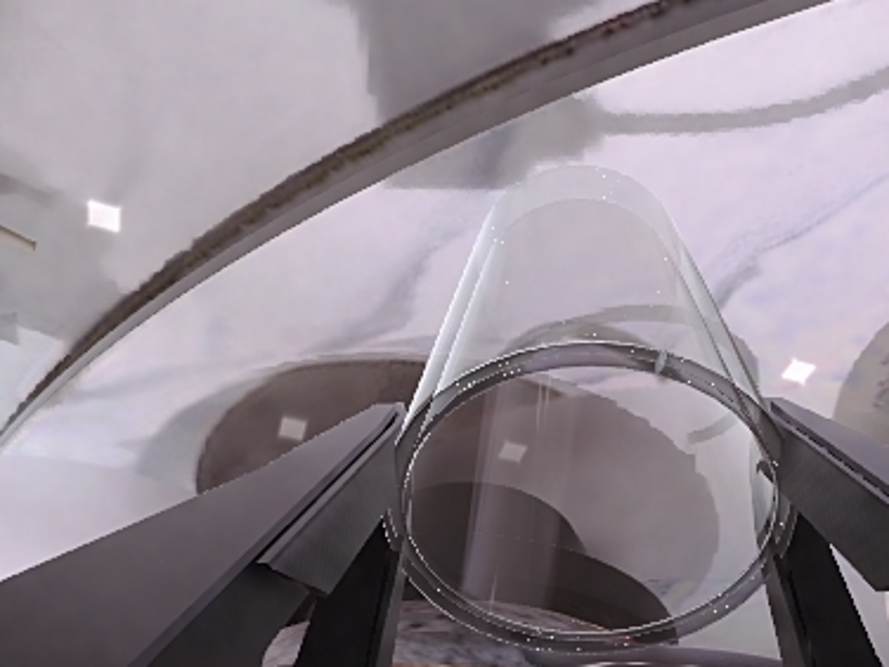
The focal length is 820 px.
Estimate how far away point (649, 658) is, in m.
0.211
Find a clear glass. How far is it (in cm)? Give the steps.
Position in the image: (540, 516)
Endpoints: (468, 258), (663, 643)
Size in the image = √((663 - 468)² + (643 - 258)²) = 432 px
Physical size ≈ 6.5 cm
Distance from the camera = focal length · physical size / size in the image = 820 · 6.5 / 432 = 12.3 cm
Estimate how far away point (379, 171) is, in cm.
26.5
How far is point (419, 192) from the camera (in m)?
0.264
